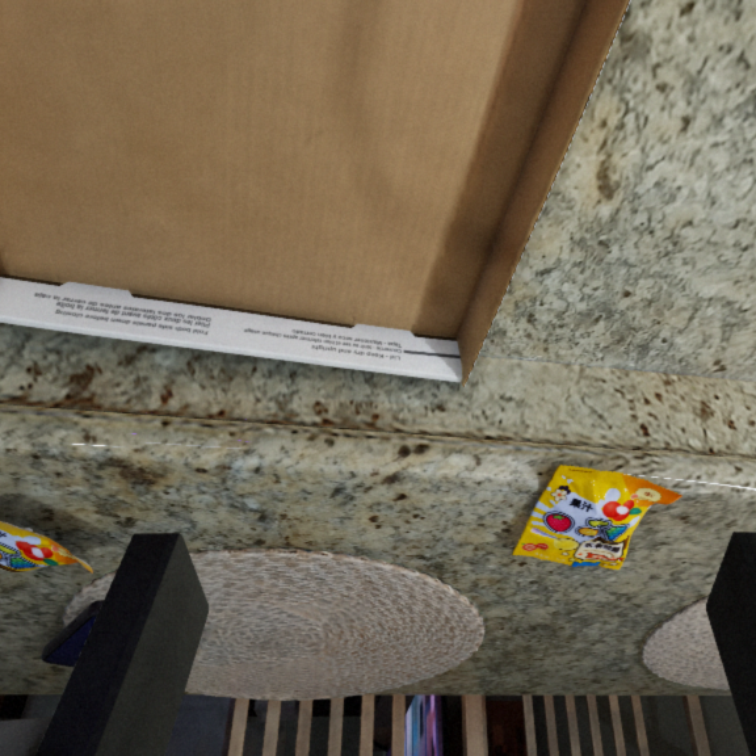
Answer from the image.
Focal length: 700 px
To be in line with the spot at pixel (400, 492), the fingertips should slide 1.6 inches to the left.
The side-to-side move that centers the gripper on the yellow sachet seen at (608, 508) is 4.0 inches to the right.
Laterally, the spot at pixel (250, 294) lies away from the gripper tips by 5.7 inches to the left.
